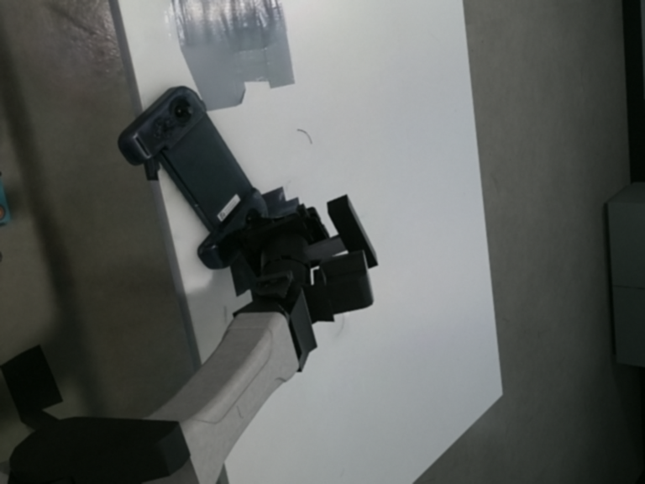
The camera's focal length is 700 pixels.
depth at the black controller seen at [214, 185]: 0.90 meters
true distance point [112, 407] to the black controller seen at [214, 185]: 0.99 meters
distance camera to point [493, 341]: 1.52 meters
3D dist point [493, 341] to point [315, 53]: 0.79 meters
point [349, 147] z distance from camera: 1.12 meters
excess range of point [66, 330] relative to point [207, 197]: 0.70 meters
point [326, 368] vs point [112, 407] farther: Point [112, 407]
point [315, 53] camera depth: 1.05 meters
